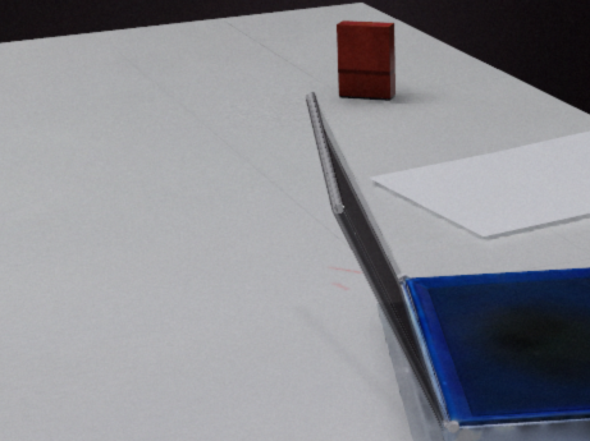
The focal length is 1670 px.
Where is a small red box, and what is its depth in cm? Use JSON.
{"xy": [376, 53], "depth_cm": 95.9}
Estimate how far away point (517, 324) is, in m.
0.610
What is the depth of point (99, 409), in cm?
59.7
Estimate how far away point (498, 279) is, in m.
0.651
